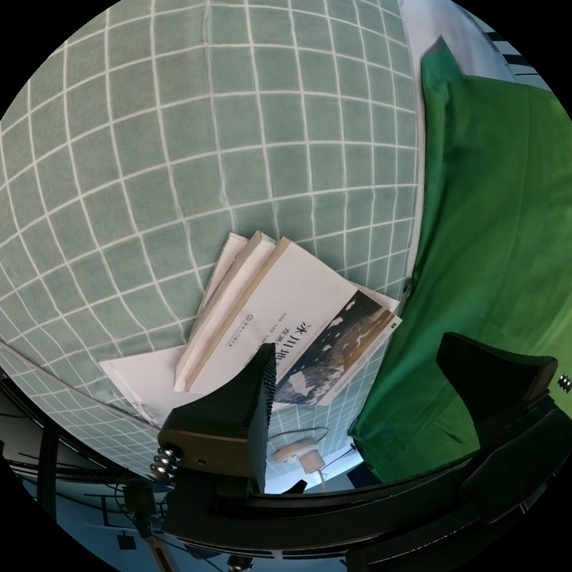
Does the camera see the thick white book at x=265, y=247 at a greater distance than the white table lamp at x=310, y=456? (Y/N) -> N
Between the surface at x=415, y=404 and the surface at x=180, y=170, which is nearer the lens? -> Looks like the surface at x=180, y=170.
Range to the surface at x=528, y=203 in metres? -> 0.138 metres from the camera.
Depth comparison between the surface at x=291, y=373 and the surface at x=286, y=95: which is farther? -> The surface at x=291, y=373 is the farther one.
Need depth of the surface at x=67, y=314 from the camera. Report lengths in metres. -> 0.149 metres or so.
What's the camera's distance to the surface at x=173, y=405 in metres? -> 0.261 metres, roughly.
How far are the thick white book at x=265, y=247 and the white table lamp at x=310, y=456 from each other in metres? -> Around 0.620 metres, point to point.
